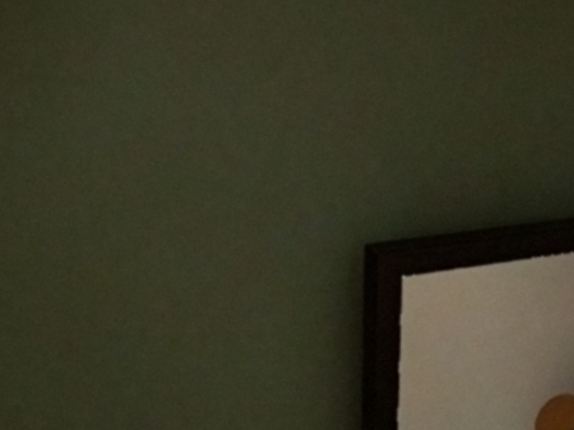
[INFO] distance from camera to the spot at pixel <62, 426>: 54.3 cm
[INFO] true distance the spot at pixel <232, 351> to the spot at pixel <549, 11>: 35.2 cm
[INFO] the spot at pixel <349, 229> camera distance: 57.0 cm
